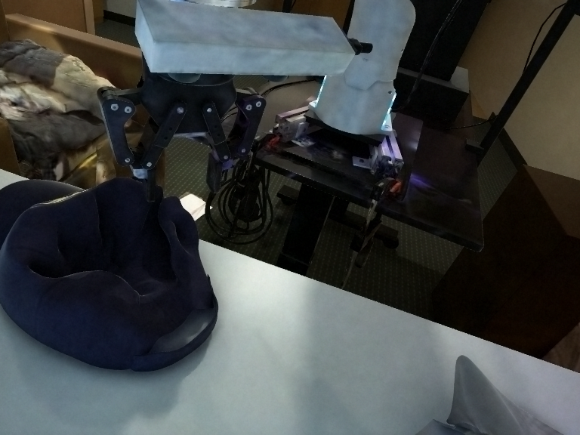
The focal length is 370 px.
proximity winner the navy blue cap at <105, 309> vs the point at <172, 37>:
the point at <172, 37>
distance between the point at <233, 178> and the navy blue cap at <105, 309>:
579 millimetres
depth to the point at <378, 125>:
766 millimetres
